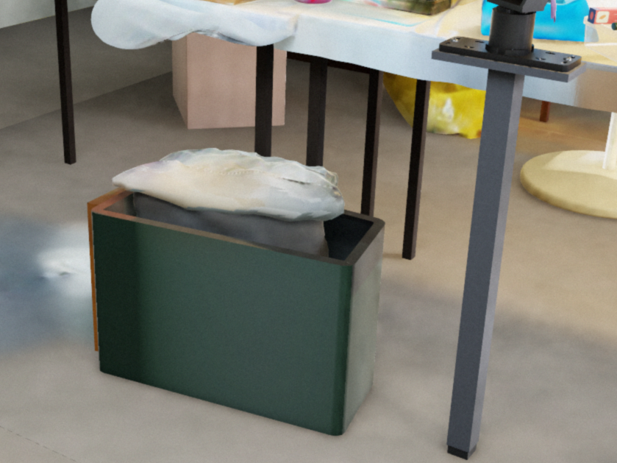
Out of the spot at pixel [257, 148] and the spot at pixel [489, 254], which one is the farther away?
The spot at pixel [257, 148].
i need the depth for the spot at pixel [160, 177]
Around 191cm.
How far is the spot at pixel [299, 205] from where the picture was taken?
Around 184cm.
